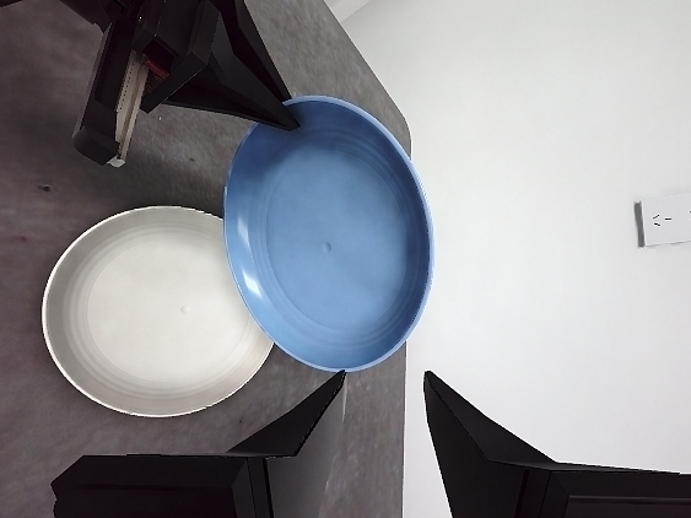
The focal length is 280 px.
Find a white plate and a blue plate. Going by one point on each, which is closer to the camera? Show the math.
White plate: at (124, 332), depth ≈ 24.7 cm
Blue plate: at (309, 200), depth ≈ 22.4 cm
Depths: 22.4 < 24.7
Closer: blue plate
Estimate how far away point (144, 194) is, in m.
0.267
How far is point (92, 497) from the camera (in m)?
0.043
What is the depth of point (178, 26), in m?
0.115
